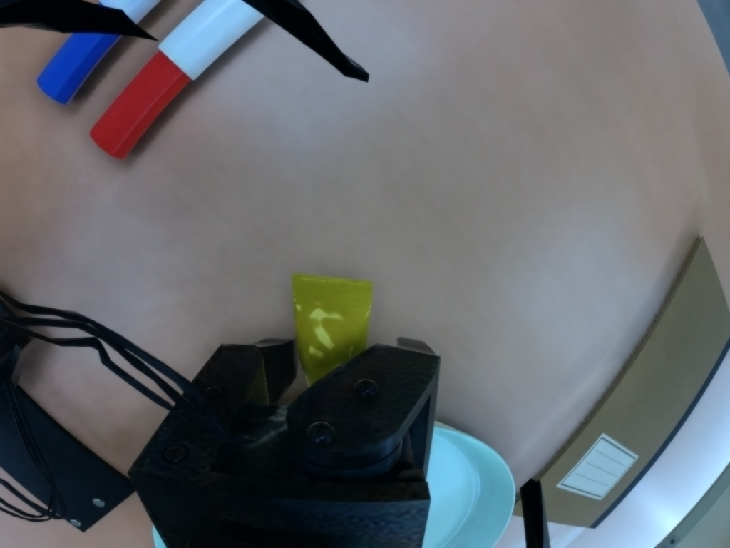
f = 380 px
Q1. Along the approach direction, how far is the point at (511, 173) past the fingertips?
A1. Estimated 4.3 centimetres.

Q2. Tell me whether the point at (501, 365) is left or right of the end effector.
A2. Looks like right.

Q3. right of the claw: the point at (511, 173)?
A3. Yes

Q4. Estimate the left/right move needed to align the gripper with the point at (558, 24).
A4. About 8.7 centimetres to the right, I think.

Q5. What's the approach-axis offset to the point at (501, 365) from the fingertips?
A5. 4.4 centimetres more.

